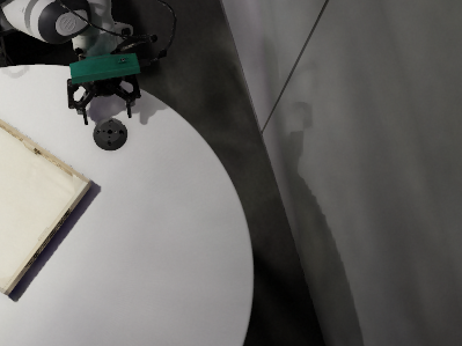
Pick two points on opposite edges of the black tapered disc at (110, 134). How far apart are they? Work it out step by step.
Real size ≈ 7.3 cm
Edge pixels: (92, 134), (127, 134)
Apparent size = 127 - 92 = 35 px
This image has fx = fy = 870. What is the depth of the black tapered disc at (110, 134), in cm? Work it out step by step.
Distance from the camera = focal length * real size / apparent size = 870 * 7.3 / 35 = 181.5 cm
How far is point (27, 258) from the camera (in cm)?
175.4
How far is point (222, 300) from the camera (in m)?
1.84
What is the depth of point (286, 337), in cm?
288.0
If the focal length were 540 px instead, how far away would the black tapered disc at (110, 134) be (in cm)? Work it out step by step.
Distance from the camera = focal length * real size / apparent size = 540 * 7.3 / 35 = 112.6 cm
